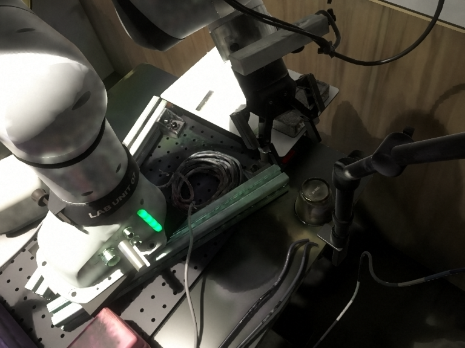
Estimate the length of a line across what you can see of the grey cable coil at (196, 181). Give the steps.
Real span ~ 13.6 cm
Edge pixels: (171, 194), (239, 162)
Span in pixels = sqrt((239 - 171)**2 + (194 - 162)**2) = 75 px
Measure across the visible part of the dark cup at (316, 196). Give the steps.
Real span ~ 8.4 cm
Edge pixels: (310, 225), (320, 178)
Span in pixels = sqrt((320 - 310)**2 + (225 - 178)**2) = 48 px
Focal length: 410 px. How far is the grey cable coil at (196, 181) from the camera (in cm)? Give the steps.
Distance = focal length * real span / span in pixels = 410 * 13.6 / 75 = 74.3 cm
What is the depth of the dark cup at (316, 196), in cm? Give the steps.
Distance = focal length * real span / span in pixels = 410 * 8.4 / 48 = 71.8 cm
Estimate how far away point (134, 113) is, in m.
0.90
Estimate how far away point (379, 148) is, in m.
0.37
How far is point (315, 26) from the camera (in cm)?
52.2
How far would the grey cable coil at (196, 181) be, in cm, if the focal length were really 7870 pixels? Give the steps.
Distance = focal length * real span / span in pixels = 7870 * 13.6 / 75 = 1427.1 cm
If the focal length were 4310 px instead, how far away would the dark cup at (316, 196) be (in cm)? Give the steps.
Distance = focal length * real span / span in pixels = 4310 * 8.4 / 48 = 754.2 cm
